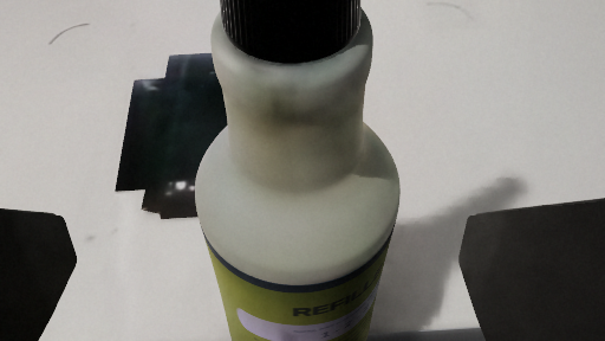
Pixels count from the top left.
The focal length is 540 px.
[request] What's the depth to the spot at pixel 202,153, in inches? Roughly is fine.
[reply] 14 inches.
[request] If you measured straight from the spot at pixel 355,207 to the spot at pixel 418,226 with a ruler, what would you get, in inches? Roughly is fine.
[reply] 6 inches.
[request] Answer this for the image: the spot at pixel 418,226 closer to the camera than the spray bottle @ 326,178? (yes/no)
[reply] No.
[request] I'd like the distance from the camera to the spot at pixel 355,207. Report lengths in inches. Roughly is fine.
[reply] 6 inches.
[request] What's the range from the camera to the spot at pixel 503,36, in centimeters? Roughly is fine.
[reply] 43 centimeters.
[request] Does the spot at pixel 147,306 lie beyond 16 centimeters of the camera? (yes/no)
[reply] Yes.
